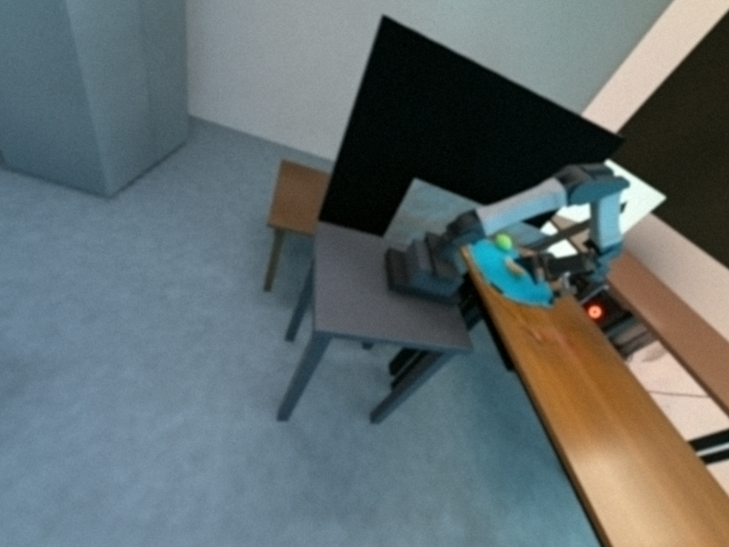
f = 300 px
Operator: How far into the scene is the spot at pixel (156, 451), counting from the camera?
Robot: Approximately 0.96 m.
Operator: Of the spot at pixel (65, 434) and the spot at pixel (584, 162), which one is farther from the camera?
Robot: The spot at pixel (584, 162).
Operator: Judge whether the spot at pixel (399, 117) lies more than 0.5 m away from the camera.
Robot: Yes.
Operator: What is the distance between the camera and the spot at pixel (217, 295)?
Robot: Approximately 1.43 m.
